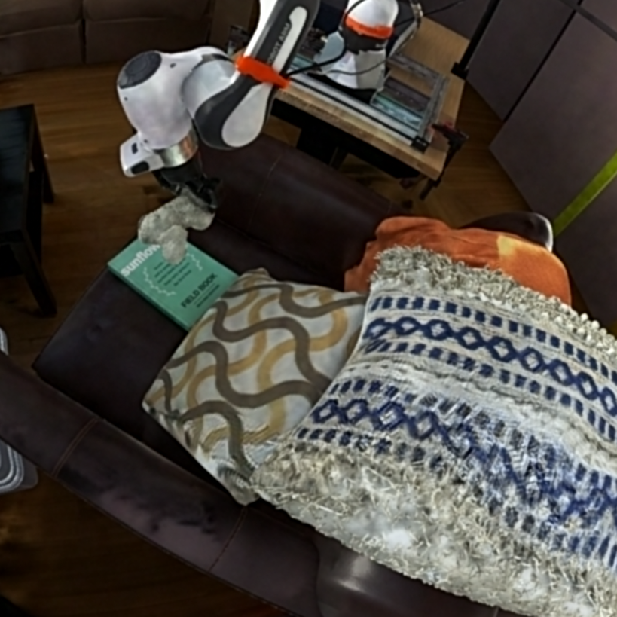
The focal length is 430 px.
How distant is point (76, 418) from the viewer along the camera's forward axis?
54.9 centimetres

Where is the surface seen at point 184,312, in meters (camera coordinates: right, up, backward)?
(-0.243, -0.009, -0.818)

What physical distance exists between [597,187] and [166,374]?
1962mm

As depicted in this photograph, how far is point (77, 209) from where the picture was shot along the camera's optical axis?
1453 mm

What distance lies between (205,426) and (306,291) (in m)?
0.27

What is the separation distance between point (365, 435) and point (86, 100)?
2.11 meters

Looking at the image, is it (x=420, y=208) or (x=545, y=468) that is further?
(x=420, y=208)

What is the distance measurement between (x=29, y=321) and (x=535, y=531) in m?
1.43

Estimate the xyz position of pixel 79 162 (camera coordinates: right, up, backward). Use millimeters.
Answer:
(-963, 620, -1564)

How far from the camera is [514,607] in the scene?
13.51 inches

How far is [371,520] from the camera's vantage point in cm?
38.4

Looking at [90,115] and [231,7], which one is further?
[231,7]

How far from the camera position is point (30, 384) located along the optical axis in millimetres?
545

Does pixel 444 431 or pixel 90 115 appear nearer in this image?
pixel 444 431

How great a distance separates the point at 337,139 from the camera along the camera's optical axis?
1004 millimetres

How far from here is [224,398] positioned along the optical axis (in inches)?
23.54

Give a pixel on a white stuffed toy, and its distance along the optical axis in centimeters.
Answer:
(151, 227), 70.1 centimeters

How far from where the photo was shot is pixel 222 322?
714mm
